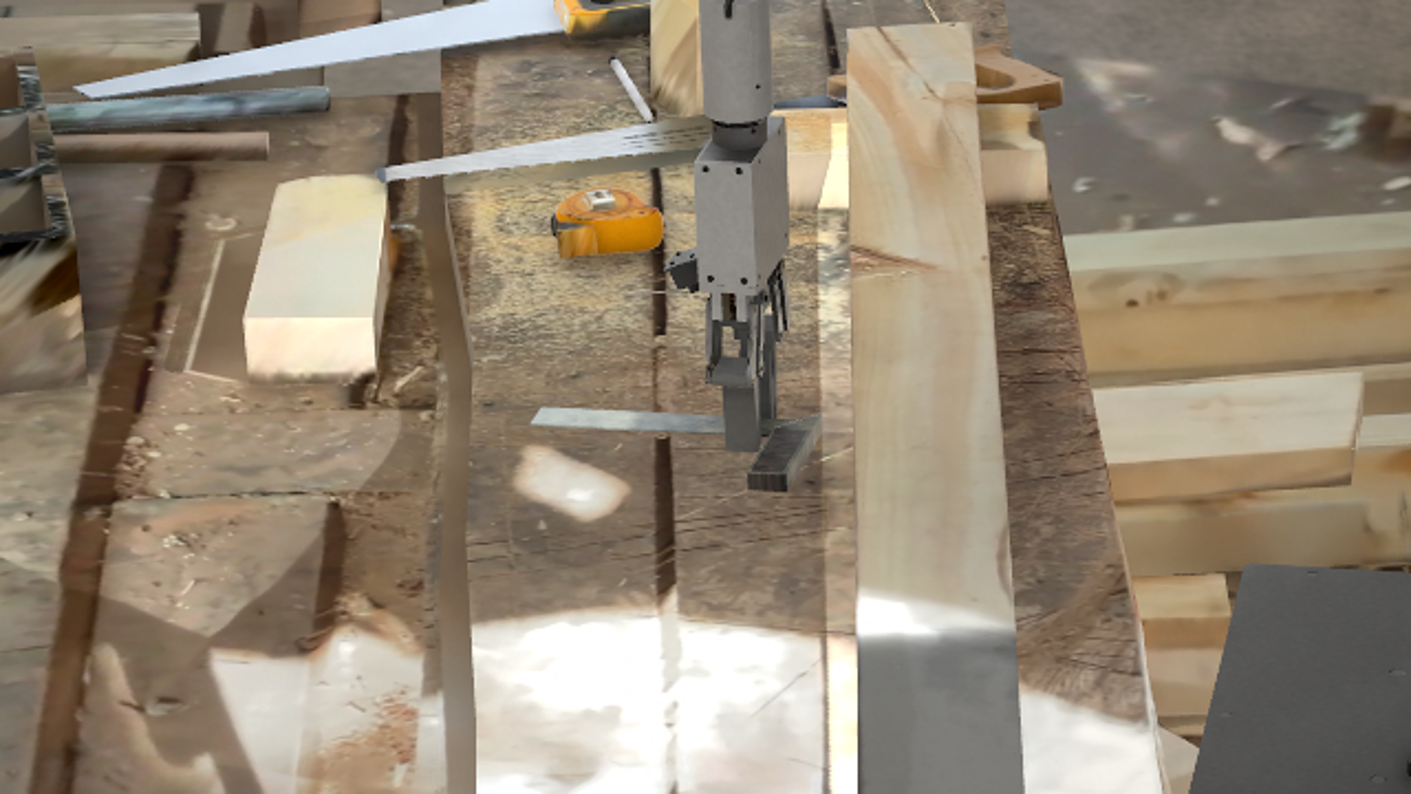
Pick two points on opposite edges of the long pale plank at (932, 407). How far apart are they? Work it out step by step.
Real size ≈ 9.9 cm
Edge pixels: (853, 409), (1000, 406)
Size in pixels = √((1000 - 853)² + (409 - 406)²) = 147 px
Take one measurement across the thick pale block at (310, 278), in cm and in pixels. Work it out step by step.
Real size ≈ 9.9 cm
Edge pixels: (256, 273), (385, 286)
Size in pixels = √((385 - 256)² + (286 - 273)²) = 130 px
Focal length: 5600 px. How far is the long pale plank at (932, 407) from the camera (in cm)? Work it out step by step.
Depth = focal length × real size / size in pixels = 5600 × 9.9 / 147 = 377.1 cm
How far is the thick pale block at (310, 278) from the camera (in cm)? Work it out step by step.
Depth = focal length × real size / size in pixels = 5600 × 9.9 / 130 = 426.5 cm
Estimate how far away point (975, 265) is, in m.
3.961
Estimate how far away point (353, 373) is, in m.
4.101
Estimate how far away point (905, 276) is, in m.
3.949
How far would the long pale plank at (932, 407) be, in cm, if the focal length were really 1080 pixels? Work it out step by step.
Depth = focal length × real size / size in pixels = 1080 × 9.9 / 147 = 72.7 cm
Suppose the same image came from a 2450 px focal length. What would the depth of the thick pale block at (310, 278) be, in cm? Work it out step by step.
Depth = focal length × real size / size in pixels = 2450 × 9.9 / 130 = 186.6 cm
